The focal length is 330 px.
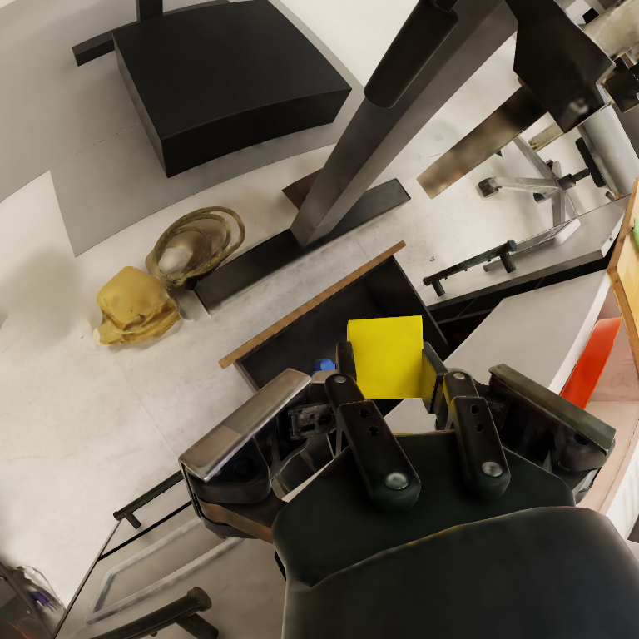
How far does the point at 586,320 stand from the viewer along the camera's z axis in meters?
0.192

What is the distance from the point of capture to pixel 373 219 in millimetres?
742

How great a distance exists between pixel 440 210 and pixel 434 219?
0.154 feet

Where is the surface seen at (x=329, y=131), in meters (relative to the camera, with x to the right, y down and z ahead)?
(0.027, -0.526, 0.807)

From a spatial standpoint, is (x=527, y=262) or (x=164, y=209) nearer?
(x=527, y=262)

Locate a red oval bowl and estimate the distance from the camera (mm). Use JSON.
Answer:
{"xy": [586, 368], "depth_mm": 165}

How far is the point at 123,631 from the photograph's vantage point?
10.6 cm

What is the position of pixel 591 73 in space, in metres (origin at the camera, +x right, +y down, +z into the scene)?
(0.113, -0.102, 0.072)

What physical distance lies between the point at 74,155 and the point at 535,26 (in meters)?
0.917

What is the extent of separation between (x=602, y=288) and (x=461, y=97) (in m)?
1.292

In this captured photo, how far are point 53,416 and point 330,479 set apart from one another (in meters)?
0.731

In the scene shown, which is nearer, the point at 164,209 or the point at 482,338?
the point at 482,338

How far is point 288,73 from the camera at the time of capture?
2.061 ft

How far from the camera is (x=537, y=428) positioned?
9.8cm

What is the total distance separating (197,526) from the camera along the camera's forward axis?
0.301 m

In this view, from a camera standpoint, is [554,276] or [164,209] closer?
[554,276]

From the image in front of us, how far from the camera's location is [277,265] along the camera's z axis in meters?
0.640

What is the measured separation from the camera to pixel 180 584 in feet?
0.646
